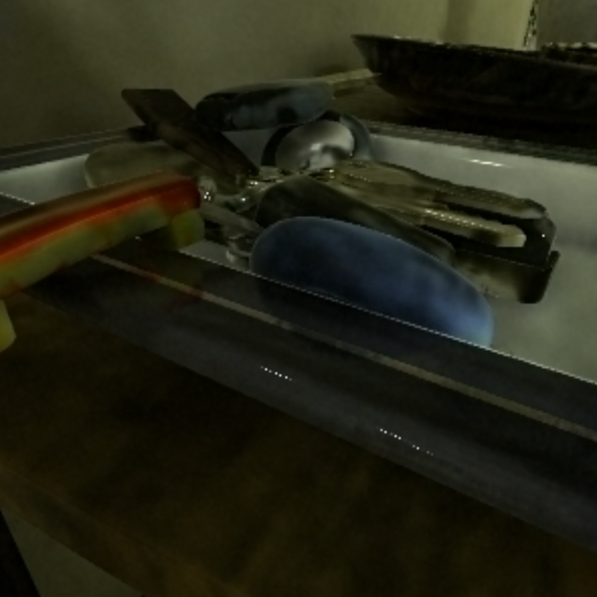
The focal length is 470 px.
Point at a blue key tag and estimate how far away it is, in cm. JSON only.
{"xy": [345, 251], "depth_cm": 5.5}
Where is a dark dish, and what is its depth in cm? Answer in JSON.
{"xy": [421, 77], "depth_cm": 30.7}
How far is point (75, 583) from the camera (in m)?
0.302
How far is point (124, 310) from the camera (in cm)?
5.3
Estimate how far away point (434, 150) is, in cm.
14.8
